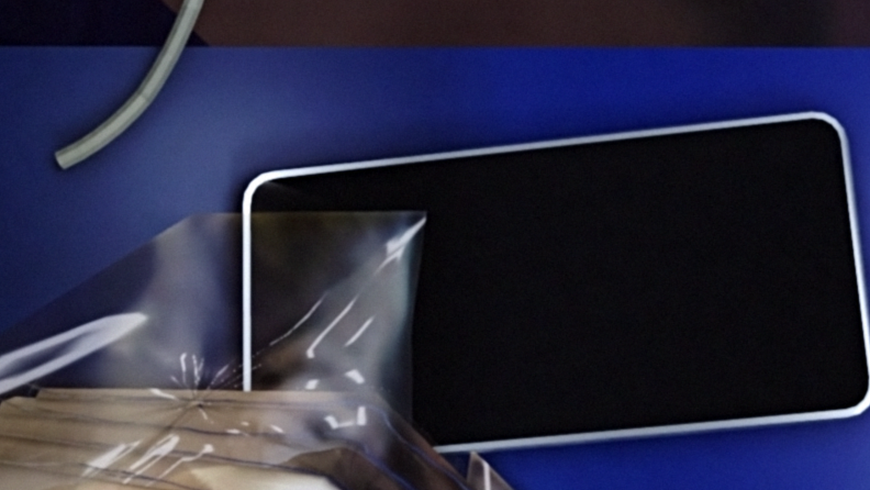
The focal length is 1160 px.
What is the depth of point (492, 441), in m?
0.286
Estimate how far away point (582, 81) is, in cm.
31.8
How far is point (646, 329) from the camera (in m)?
0.291
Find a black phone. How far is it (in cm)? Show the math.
Position in the image: (758, 315)
Edges: (542, 139), (576, 444)
Size in pixels = √((576 − 542)² + (444 − 139)²) = 307 px
Actual size ≈ 7.7 cm
Distance from the camera = focal length × actual size ÷ size in pixels = 1160 × 7.7 ÷ 307 = 29.1 cm
